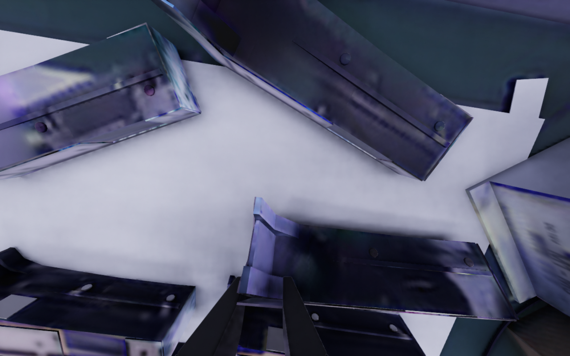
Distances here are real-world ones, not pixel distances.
how far away is the spot at (103, 331) from the spot at (211, 208)
No need to be exact. Answer: 10 cm
Range to the spot at (160, 131)? No need to be exact. Answer: 13 cm
What depth does the camera see the spot at (103, 331) at? No need to be exact. Answer: 12 cm
